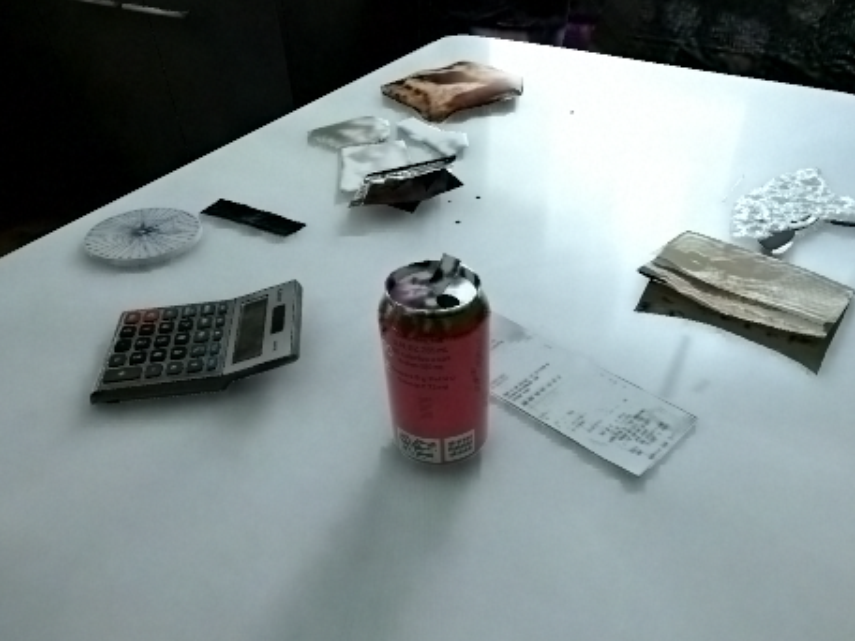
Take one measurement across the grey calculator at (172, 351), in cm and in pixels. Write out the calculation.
Actual size ≈ 14.4 cm
Edge pixels: (101, 365), (301, 327)
Size in the image = √((301 - 101)² + (365 - 327)²) = 204 px
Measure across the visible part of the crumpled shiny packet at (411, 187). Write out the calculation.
Actual size ≈ 11.0 cm
Edge pixels: (350, 201), (457, 178)
Size in the image = √((457 - 350)² + (201 - 178)²) = 109 px
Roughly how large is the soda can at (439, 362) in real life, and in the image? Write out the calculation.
Actual size ≈ 12.9 cm
Edge pixels: (427, 260), (452, 464)
Size in the image = √((452 - 427)² + (464 - 260)²) = 206 px
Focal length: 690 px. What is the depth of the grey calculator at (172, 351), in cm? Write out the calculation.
Depth = focal length × actual size / size in the image = 690 × 14.4 / 204 = 48.7 cm
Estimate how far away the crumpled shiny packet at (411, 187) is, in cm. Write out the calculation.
Depth = focal length × actual size / size in the image = 690 × 11.0 / 109 = 69.6 cm
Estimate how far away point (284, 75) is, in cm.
148.8
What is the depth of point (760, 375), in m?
0.54
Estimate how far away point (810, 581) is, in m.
0.40
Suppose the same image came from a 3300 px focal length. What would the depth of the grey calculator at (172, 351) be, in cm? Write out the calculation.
Depth = focal length × actual size / size in the image = 3300 × 14.4 / 204 = 232.9 cm
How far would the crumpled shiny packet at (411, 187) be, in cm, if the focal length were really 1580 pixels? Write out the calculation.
Depth = focal length × actual size / size in the image = 1580 × 11.0 / 109 = 159.4 cm
